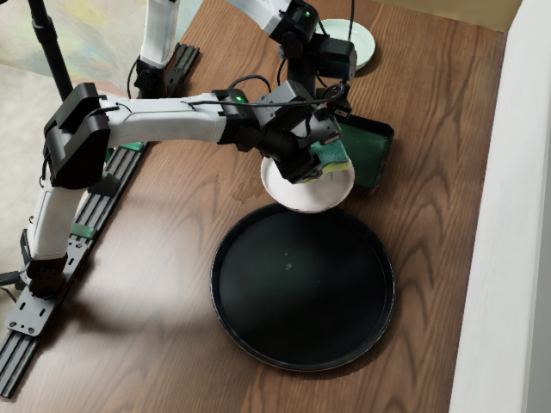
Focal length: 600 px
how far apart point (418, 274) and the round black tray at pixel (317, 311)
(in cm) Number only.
22.3
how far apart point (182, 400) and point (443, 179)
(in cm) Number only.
72.7
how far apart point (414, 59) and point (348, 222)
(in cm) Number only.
53.3
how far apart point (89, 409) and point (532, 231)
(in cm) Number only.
78.7
